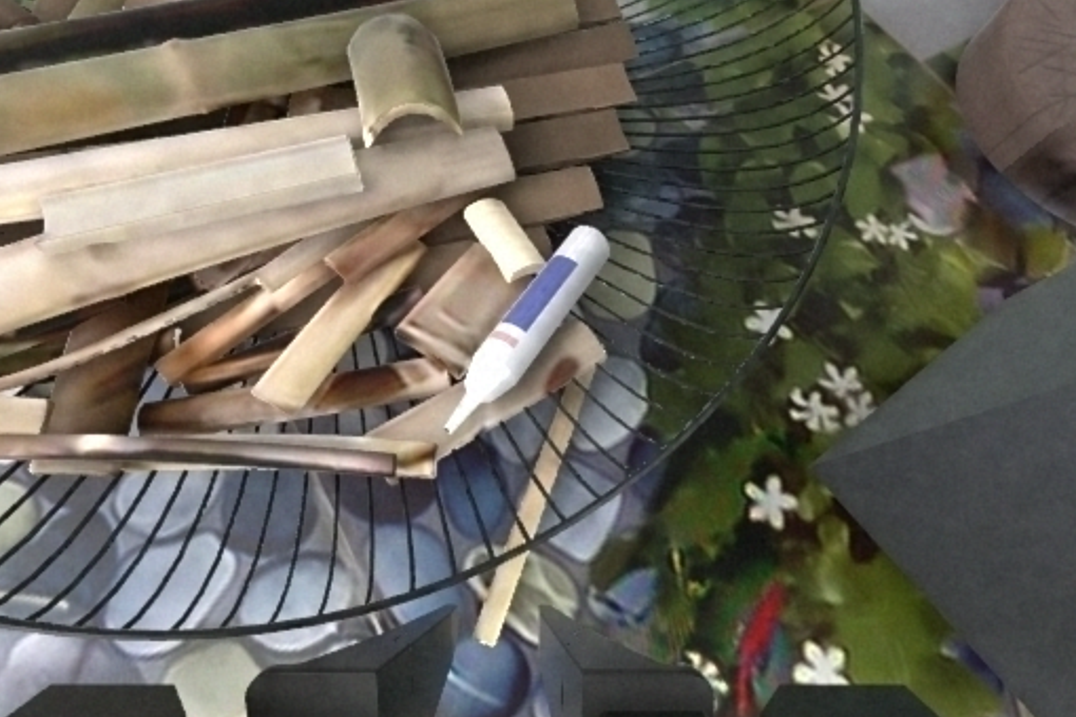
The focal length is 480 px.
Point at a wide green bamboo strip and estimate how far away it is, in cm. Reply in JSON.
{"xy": [241, 76], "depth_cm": 19.6}
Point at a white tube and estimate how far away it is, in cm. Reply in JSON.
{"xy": [511, 363], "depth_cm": 16.4}
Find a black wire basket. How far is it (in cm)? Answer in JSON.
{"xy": [127, 631], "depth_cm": 12.8}
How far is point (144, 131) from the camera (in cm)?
21.4
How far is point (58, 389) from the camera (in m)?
0.164
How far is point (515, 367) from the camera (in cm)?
16.5
